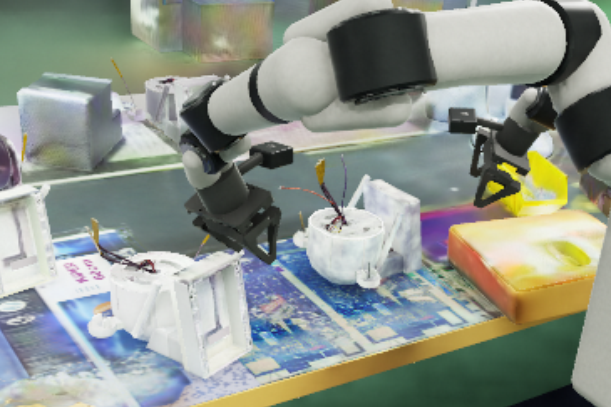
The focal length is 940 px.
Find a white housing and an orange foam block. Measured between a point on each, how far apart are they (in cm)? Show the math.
White housing: at (215, 330), depth ≈ 129.9 cm
Orange foam block: at (521, 253), depth ≈ 156.0 cm
Gap across the image ≈ 46.5 cm
Depth gap = 156.0 - 129.9 = 26.1 cm
Total distance = sqrt(gap across the image^2 + depth gap^2) = sqrt(46.5^2 + 26.1^2) = 53.3 cm
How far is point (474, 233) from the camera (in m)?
1.600
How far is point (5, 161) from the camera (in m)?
1.397
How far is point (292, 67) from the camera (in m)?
0.817
